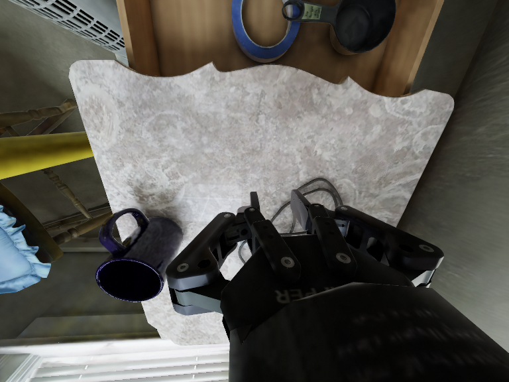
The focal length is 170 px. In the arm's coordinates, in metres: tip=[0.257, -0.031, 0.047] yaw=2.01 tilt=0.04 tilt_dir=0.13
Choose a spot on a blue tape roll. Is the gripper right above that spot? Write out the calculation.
Blue tape roll: at (272, 54)
Spot straight below the gripper: (262, 169)
Error right in the image ≈ 0.024 m
Error up in the image ≈ 0.170 m
Image right, in the arm's axes = (cos(yaw), sin(yaw)) = (cos(2.01), sin(2.01)) = (-0.425, 0.905)
Image up, in the arm's axes = (-sin(yaw), cos(yaw)) = (-0.905, -0.425)
Move = error right × image right + error up × image up = 0.024 × (-0.425, 0.905) + 0.170 × (-0.905, -0.425) = (-0.164, -0.051) m
Goal = tip + move = (0.257, -0.031) + (-0.164, -0.051) = (0.093, -0.082) m
Distance to move = √((-0.164)² + (-0.051)²) = 0.172 m
Lined up (within 0.02 m)? 0.172 ≥ 0.02, so no
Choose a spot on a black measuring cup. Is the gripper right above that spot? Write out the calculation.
Black measuring cup: at (346, 34)
Spot straight below the gripper: (262, 169)
Error right in the image ≈ 0.157 m
Error up in the image ≈ 0.205 m
Image right, in the arm's axes = (cos(yaw), sin(yaw)) = (cos(2.01), sin(2.01)) = (-0.425, 0.905)
Image up, in the arm's axes = (-sin(yaw), cos(yaw)) = (-0.905, -0.425)
Move = error right × image right + error up × image up = 0.157 × (-0.425, 0.905) + 0.205 × (-0.905, -0.425) = (-0.252, 0.055) m
Goal = tip + move = (0.257, -0.031) + (-0.252, 0.055) = (0.005, 0.024) m
Distance to move = √((-0.252)² + 0.055²) = 0.258 m
Lined up (within 0.02 m)? 0.258 ≥ 0.02, so no
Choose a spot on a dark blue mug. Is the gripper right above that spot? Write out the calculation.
Dark blue mug: at (144, 278)
Spot straight below the gripper: (262, 169)
Error right in the image ≈ -0.194 m
Error up in the image ≈ -0.154 m
Image right, in the arm's axes = (cos(yaw), sin(yaw)) = (cos(2.01), sin(2.01)) = (-0.425, 0.905)
Image up, in the arm's axes = (-sin(yaw), cos(yaw)) = (-0.905, -0.425)
Move = error right × image right + error up × image up = -0.194 × (-0.425, 0.905) + (-0.154) × (-0.905, -0.425) = (0.222, -0.110) m
Goal = tip + move = (0.257, -0.031) + (0.222, -0.110) = (0.479, -0.141) m
Distance to move = √(0.222² + (-0.110)²) = 0.248 m
Lined up (within 0.02 m)? 0.248 ≥ 0.02, so no
